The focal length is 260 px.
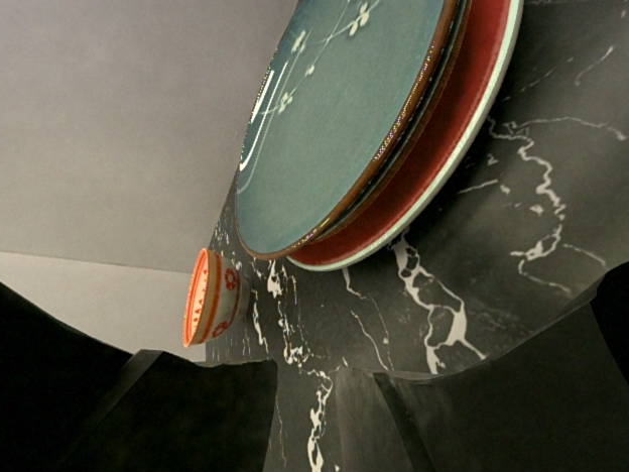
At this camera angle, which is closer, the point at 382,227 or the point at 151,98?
the point at 382,227

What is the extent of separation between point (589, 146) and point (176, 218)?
2.027 ft

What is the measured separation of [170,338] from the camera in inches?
20.05

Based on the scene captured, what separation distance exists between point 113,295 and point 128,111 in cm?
35.2

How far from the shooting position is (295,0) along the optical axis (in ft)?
1.405

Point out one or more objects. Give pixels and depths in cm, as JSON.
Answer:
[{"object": "dark teal plate", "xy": [310, 139], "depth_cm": 18.0}, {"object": "orange bowl", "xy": [216, 309], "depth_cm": 27.2}]

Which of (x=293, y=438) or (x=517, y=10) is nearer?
(x=517, y=10)

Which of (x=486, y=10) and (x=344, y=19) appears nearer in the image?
(x=486, y=10)

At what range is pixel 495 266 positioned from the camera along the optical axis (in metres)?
0.104

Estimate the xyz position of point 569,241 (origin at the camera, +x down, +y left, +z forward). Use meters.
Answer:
(0.002, -0.085, 0.088)

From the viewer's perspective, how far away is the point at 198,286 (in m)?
0.359

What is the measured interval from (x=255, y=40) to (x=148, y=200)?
358 millimetres

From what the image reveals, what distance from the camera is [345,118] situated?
0.150 meters

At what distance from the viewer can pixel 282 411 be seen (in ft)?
0.692

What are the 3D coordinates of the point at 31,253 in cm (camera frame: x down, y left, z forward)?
(3.4, 55.1, 50.9)

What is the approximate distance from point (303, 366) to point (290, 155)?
161 millimetres

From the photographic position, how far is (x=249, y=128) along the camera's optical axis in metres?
0.255

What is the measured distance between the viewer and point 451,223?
4.88 inches
